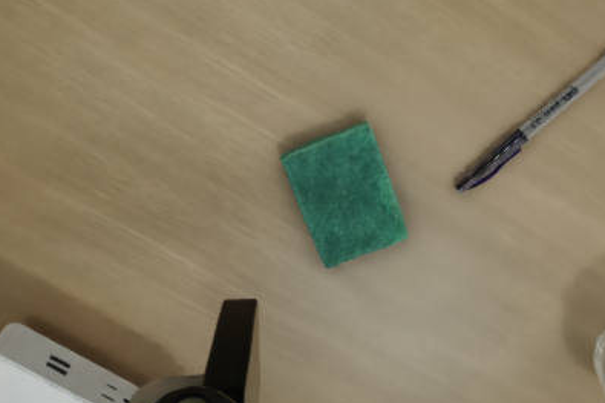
Operator: The green sponge located at 346,210 less wide than 110 millimeters?
Robot: Yep.
